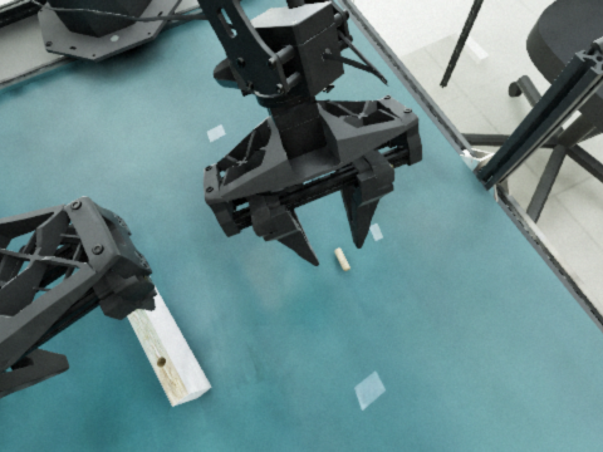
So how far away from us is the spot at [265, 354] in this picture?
roughly 32.0 cm
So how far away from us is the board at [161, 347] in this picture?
roughly 27.7 cm
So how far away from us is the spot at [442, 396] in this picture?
roughly 29.5 cm
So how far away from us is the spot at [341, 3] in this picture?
roughly 49.1 cm
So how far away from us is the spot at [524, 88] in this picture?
roughly 118.4 cm
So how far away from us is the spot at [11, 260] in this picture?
roughly 15.6 cm
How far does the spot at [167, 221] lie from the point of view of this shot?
roughly 38.1 cm
